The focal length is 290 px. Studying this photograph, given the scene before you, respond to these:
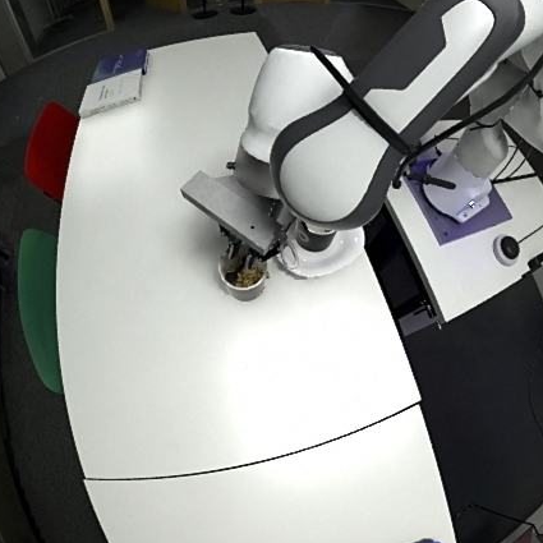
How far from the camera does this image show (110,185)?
68.8 cm

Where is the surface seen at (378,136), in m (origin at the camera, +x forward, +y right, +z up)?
(0.166, 0.070, 0.087)

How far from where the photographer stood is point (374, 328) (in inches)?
22.88

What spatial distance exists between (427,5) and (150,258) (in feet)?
2.13

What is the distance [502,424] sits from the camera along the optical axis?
3.633 ft

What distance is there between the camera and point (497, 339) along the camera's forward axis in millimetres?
1282

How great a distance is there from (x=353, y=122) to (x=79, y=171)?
849 mm

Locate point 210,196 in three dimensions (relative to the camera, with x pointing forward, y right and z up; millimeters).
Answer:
(323, -71, 86)

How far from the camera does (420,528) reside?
16.28 inches

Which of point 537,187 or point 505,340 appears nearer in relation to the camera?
point 537,187

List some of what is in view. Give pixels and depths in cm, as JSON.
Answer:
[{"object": "blue book", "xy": [114, 65], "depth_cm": 86.1}, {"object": "white book", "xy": [129, 87], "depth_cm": 79.5}]

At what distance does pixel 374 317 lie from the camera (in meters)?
0.59

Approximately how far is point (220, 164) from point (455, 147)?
58.3 cm

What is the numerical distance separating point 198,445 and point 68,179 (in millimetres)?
784

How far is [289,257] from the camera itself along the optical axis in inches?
23.92

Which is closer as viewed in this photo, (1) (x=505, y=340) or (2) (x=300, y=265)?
(2) (x=300, y=265)

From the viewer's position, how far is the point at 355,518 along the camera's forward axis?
43.6 centimetres

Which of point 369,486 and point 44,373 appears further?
point 44,373
